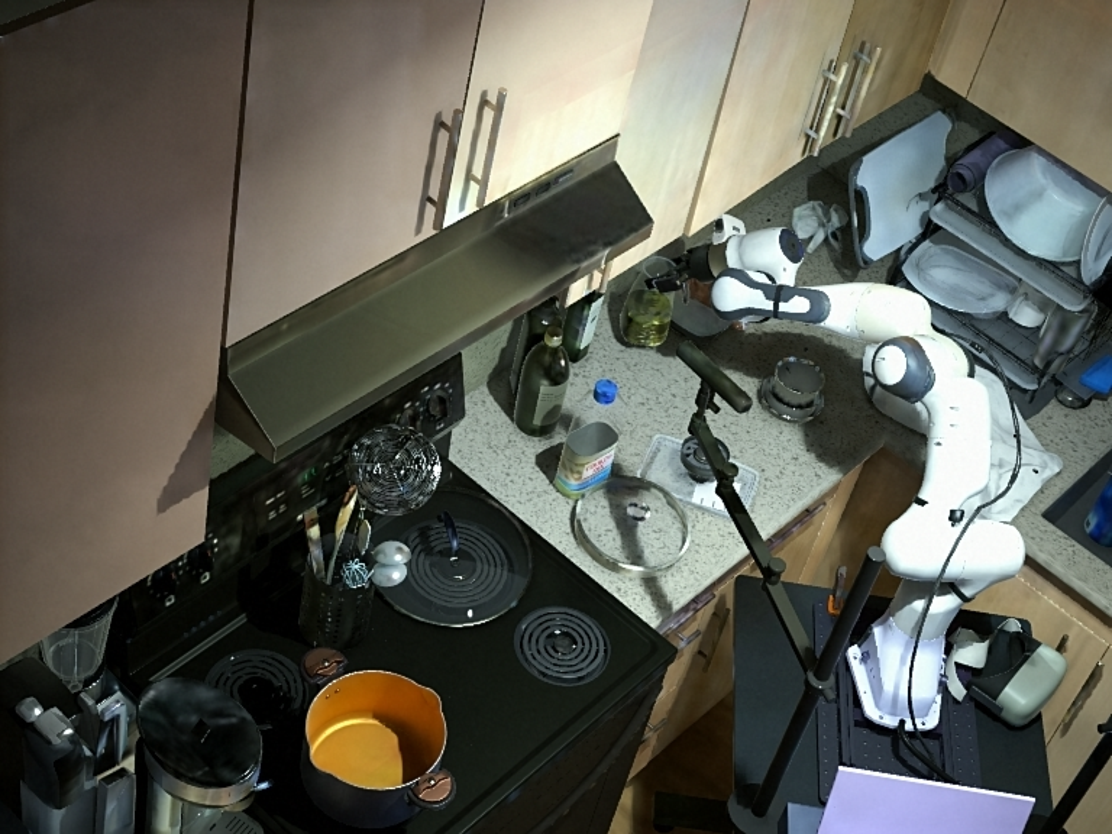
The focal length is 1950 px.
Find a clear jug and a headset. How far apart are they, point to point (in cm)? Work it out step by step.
Clear jug: at (647, 314), depth: about 394.8 cm
Headset: at (1025, 676), depth: about 362.6 cm
Difference in the image plane: about 97.2 cm
Depth difference = 394.8 - 362.6 = 32.2 cm
Straight-line distance = sqrt(difference in the image plane^2 + depth difference^2) = sqrt(97.2^2 + 32.2^2) = 102.4 cm
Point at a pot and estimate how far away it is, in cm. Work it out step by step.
Position in the image: (387, 757)
Edge pixels: (376, 670), (378, 828)
Apparent size = sqrt((378 - 376)^2 + (828 - 670)^2) = 158 px
Real size: about 25.2 cm
Depth = focal length * real size / apparent size = 1950 * 25.2 / 158 = 311.0 cm
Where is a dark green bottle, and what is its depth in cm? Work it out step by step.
Position in the image: (542, 411)
Edge pixels: (519, 376), (567, 386)
Apparent size = sqrt((567 - 519)^2 + (386 - 376)^2) = 49 px
Real size: about 9.3 cm
Depth = focal length * real size / apparent size = 1950 * 9.3 / 49 = 370.1 cm
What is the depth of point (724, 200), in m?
3.443
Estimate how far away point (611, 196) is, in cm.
296.6
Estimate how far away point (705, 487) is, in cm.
381.5
